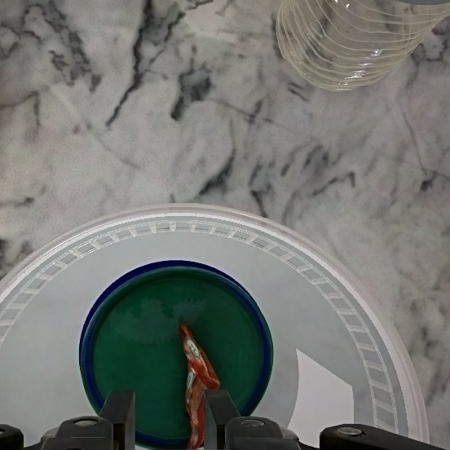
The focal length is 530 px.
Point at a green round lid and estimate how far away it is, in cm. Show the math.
Location: (165, 299)
Edges: (176, 266), (176, 441)
Size in pixels = 441 − 266 = 175 px
True size ≈ 8.3 cm
Distance = focal length × true size / size in pixels = 530 × 8.3 / 175 = 25.1 cm
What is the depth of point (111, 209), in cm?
26.6
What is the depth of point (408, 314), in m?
0.261
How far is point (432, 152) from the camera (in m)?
0.265
